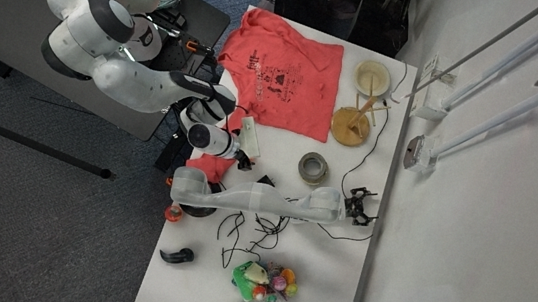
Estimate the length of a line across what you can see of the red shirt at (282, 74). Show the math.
Physical size ≈ 46.6 cm
Edge pixels: (224, 67), (338, 81)
Size in pixels = √((338 - 224)² + (81 - 67)²) = 115 px
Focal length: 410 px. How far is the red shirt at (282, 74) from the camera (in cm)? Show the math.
Depth = focal length · physical size / size in pixels = 410 · 46.6 / 115 = 166.1 cm
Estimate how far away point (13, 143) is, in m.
2.16
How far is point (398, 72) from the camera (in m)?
1.77
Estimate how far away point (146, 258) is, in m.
2.17
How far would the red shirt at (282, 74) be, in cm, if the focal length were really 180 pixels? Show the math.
Depth = focal length · physical size / size in pixels = 180 · 46.6 / 115 = 72.9 cm
